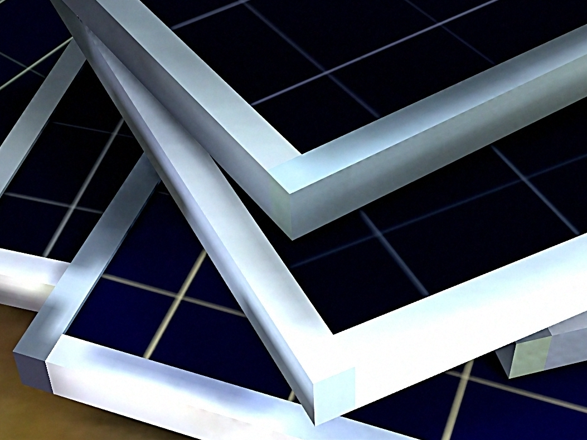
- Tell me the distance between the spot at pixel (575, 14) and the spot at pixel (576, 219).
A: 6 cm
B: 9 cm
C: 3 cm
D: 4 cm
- A: 6 cm
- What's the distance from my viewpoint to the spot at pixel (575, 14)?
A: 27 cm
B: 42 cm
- A: 27 cm
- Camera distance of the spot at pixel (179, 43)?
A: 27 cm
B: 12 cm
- A: 27 cm
